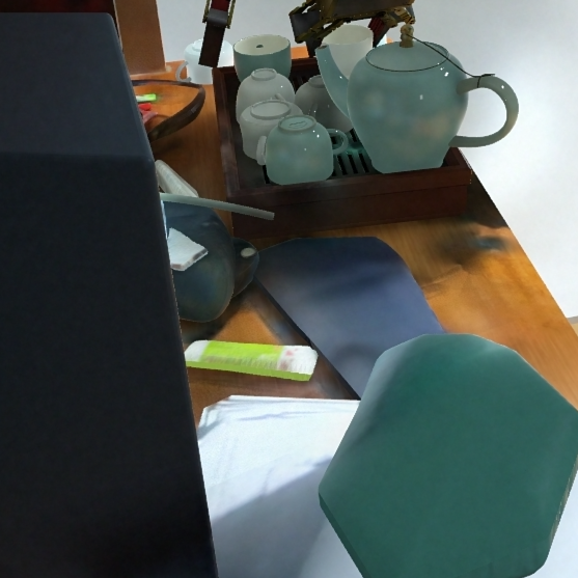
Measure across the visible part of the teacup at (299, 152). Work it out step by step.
Actual size ≈ 6.7 cm
Opposite edges: (267, 136), (333, 169)
Size in pixels = sqrt((333 - 267)^2 + (169 - 136)^2) = 74 px
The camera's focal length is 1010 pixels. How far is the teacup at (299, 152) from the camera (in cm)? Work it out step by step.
Distance from the camera = focal length * actual size / size in pixels = 1010 * 6.7 / 74 = 91.4 cm
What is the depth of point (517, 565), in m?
0.54
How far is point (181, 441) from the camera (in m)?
0.49
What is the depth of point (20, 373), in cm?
49.4
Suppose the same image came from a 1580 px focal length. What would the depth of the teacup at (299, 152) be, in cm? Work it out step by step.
Distance from the camera = focal length * actual size / size in pixels = 1580 * 6.7 / 74 = 143.1 cm
